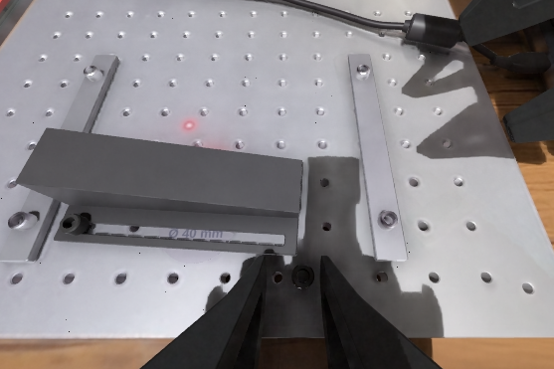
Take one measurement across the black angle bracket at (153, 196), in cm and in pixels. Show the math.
Physical size ≈ 12.4 cm
Endpoints: (16, 179), (299, 215)
Apparent size = √((299 - 16)² + (215 - 179)²) = 285 px
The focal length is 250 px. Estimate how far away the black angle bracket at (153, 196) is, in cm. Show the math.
Depth = focal length · physical size / apparent size = 250 · 12.4 / 285 = 10.9 cm
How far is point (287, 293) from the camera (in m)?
0.115
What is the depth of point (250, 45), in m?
0.185
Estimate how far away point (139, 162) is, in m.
0.116
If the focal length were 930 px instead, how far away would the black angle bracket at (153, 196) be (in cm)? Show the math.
Depth = focal length · physical size / apparent size = 930 · 12.4 / 285 = 40.5 cm
